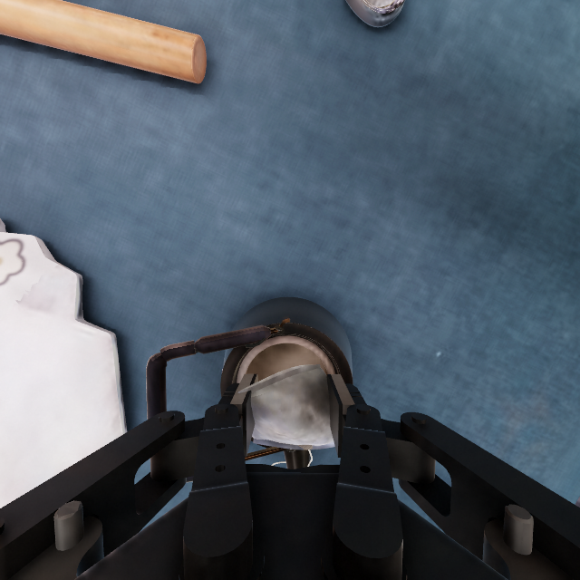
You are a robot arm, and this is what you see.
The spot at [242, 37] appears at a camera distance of 8.2 inches.
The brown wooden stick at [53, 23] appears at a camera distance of 7.3 inches.
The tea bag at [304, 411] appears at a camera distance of 5.2 inches.
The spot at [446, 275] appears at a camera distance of 8.6 inches.
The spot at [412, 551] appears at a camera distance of 2.2 inches.
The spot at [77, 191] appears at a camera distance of 8.6 inches.
